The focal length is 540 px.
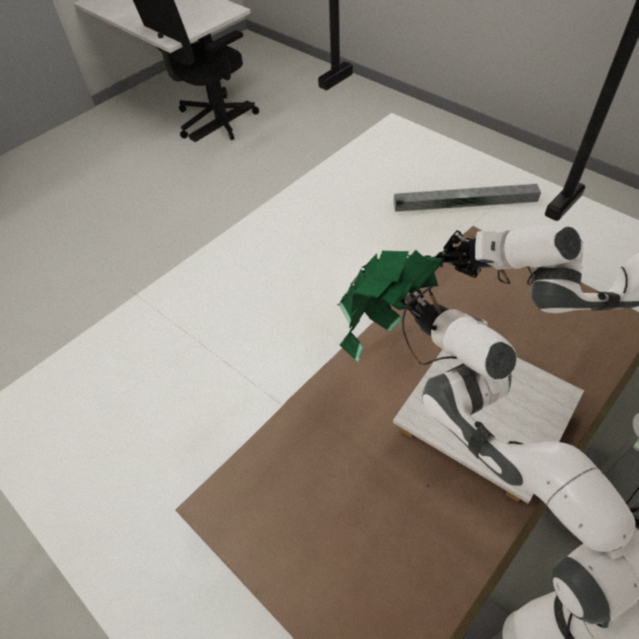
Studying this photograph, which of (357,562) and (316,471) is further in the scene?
(316,471)

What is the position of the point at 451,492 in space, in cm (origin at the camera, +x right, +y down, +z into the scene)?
(38.7, 50.7, 158.5)

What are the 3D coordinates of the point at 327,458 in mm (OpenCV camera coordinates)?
(24, 427, 1667)

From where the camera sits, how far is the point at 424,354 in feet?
6.182

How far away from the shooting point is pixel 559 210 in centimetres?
98.8

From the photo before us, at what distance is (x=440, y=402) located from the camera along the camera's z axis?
1050mm

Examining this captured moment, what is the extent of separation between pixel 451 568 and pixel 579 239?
3.028ft

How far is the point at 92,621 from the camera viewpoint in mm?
2095

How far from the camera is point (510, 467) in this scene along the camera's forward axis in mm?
960

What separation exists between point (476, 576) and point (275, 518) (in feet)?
1.866

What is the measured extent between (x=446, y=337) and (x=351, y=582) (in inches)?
30.54

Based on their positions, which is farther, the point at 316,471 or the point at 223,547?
the point at 316,471

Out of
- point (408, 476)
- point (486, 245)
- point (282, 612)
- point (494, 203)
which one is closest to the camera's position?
point (486, 245)

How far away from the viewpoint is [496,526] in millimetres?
1520

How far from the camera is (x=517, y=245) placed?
3.826ft

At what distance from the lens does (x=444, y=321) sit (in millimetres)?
1113

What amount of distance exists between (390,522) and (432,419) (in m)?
0.322
